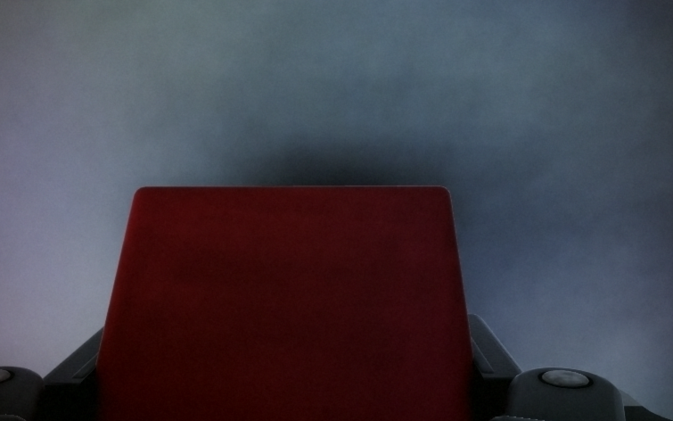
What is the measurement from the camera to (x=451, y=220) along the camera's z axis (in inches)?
4.30

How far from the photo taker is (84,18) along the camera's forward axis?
0.446ft

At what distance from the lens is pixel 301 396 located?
0.091 metres

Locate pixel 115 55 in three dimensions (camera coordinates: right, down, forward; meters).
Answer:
(-0.043, -0.030, 0.139)

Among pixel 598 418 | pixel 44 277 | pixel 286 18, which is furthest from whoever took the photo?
pixel 44 277

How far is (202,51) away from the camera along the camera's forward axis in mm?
138

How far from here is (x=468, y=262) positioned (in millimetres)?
159

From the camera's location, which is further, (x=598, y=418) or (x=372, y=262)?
(x=372, y=262)

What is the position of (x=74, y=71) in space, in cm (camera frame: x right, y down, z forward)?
(-5.1, -2.7, 14.1)

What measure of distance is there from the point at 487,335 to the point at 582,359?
0.249 ft

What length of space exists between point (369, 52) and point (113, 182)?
60 mm

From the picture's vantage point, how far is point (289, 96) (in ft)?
0.466

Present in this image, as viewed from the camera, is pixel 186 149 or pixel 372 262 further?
pixel 186 149

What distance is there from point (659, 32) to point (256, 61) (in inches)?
2.97

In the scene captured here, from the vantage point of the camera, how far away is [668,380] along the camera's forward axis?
0.173 meters

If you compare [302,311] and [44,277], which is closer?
[302,311]

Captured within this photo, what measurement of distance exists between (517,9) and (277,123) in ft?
0.166

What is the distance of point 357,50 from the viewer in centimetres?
13.7

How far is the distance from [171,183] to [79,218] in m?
0.023

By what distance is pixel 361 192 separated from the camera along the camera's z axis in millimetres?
112

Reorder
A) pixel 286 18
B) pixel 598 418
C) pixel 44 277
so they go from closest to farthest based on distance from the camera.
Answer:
pixel 598 418, pixel 286 18, pixel 44 277

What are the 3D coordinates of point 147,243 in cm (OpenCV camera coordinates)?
(-2.8, 0.5, 10.6)
